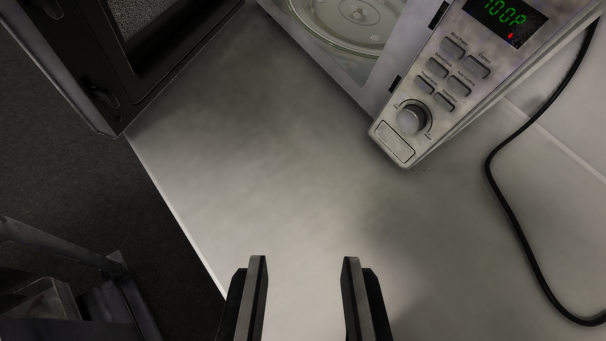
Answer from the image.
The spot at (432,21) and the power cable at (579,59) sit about 29.4 cm from each other.
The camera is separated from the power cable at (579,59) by 38.4 cm.
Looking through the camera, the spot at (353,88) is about 39.5 cm away.
